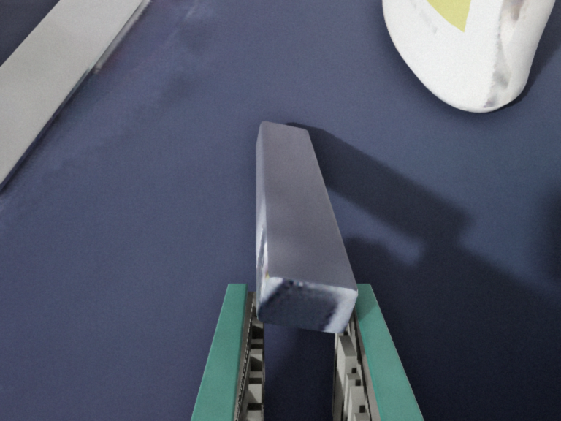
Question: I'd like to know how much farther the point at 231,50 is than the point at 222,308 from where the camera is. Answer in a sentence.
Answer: The gap is 100 mm.

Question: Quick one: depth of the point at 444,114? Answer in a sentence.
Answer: I'd estimate 179 mm.

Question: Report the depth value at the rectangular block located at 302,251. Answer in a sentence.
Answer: The rectangular block located at 302,251 sits about 90 mm away.

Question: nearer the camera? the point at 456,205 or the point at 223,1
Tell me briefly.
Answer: The point at 456,205.

